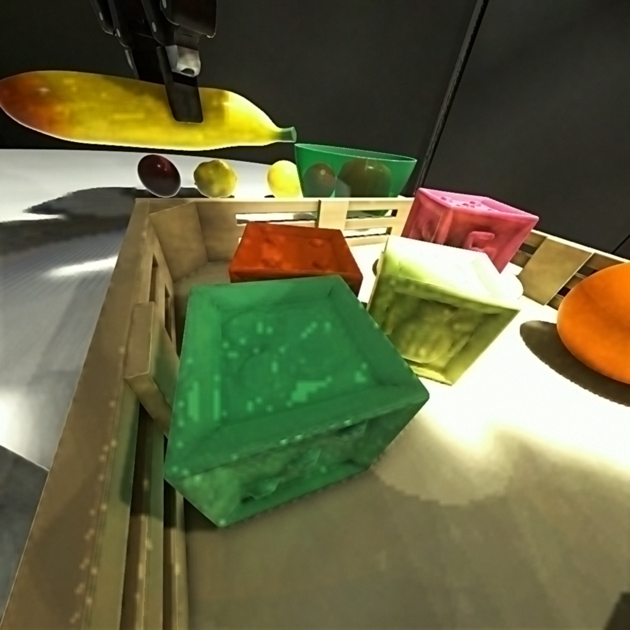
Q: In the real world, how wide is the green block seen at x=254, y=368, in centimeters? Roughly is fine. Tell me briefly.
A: Approximately 5cm.
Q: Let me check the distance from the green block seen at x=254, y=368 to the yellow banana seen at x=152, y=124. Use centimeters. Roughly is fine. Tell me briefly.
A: 20cm or so.
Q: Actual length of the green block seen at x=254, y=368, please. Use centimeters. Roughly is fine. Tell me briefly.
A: It comes to about 7cm.
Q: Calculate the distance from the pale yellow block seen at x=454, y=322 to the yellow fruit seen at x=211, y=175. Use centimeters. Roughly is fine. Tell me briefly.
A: Somewhere around 36cm.
